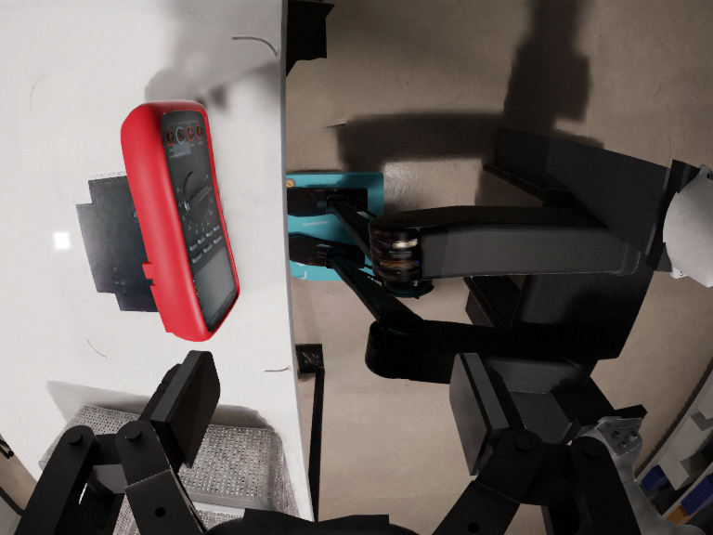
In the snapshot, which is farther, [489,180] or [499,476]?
[489,180]

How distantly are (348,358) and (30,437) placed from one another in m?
1.074

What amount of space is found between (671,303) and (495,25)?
1519 millimetres

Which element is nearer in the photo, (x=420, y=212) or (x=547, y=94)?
(x=420, y=212)

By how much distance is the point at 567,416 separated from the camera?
0.606 m

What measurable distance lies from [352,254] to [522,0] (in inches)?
38.14

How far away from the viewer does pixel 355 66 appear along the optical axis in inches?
36.29

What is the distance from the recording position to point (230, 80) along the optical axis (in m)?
0.271

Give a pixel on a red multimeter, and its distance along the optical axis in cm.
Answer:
(164, 205), 23.0 cm

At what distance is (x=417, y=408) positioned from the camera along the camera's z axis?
1.465 metres

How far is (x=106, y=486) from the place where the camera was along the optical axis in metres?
0.074

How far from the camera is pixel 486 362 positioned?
658 millimetres

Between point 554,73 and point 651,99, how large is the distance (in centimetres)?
46.5

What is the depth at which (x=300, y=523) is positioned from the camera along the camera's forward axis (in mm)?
62

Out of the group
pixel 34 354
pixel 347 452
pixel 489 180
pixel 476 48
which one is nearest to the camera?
pixel 34 354

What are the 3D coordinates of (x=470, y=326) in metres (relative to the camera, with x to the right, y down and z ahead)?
(0.244, 0.126, 0.748)

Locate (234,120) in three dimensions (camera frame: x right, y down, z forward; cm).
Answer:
(-10.6, -12.7, 28.6)

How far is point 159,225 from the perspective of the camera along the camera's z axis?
236mm
